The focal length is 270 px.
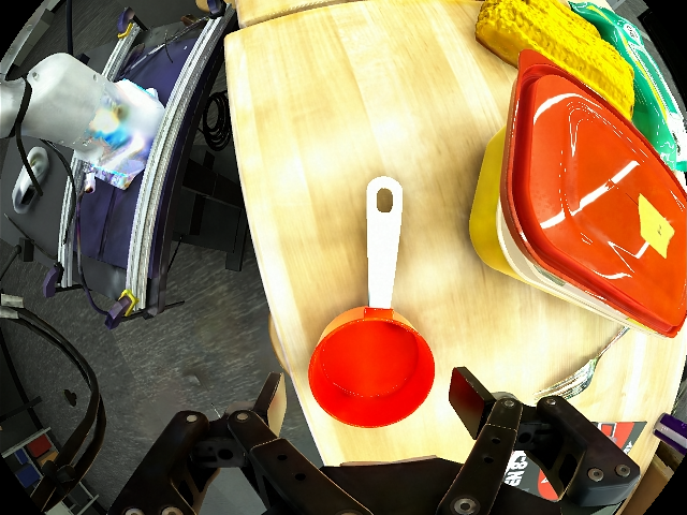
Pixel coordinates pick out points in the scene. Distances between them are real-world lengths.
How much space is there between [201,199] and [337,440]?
1.093 meters

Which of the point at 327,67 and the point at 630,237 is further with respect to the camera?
the point at 327,67

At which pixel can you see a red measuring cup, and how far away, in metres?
[393, 372], 0.174 metres

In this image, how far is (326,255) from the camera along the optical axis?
0.576ft

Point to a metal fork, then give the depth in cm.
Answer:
[592,365], 15.7 cm

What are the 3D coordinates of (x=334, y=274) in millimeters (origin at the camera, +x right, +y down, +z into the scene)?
(-6, 11, 176)

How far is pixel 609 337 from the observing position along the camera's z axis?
17.1cm

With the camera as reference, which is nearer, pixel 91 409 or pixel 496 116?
pixel 91 409

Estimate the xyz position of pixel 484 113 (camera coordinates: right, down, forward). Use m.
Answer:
(0.108, -0.110, 0.168)

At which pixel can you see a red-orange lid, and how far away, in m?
(561, 164), 0.087 m

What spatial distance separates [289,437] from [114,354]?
1226mm

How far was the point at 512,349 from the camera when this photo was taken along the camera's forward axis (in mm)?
174

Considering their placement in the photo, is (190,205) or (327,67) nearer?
(327,67)

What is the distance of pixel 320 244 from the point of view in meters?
0.175

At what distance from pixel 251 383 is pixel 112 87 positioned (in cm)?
130.6

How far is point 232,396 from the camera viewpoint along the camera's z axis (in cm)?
120.6

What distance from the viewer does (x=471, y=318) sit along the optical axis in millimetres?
174

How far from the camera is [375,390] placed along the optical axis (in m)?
0.175

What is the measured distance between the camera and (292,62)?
0.561 feet

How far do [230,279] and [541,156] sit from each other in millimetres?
1250
